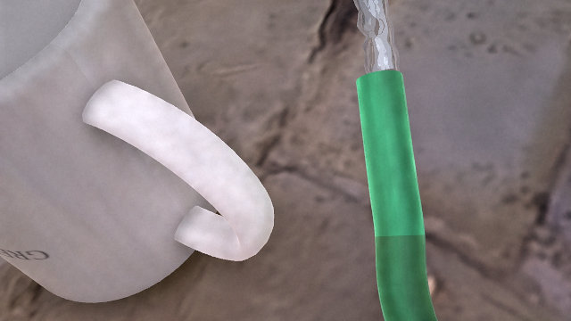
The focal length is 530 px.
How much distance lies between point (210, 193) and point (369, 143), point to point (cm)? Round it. Approximately 5 cm
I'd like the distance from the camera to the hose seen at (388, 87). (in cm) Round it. Approximately 14 cm
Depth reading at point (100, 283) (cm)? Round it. Approximately 18 cm
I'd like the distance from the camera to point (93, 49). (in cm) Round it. Approximately 13 cm
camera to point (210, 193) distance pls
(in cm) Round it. Approximately 13 cm
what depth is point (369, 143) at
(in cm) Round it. Approximately 14 cm
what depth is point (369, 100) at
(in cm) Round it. Approximately 14 cm
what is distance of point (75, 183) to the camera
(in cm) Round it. Approximately 14 cm
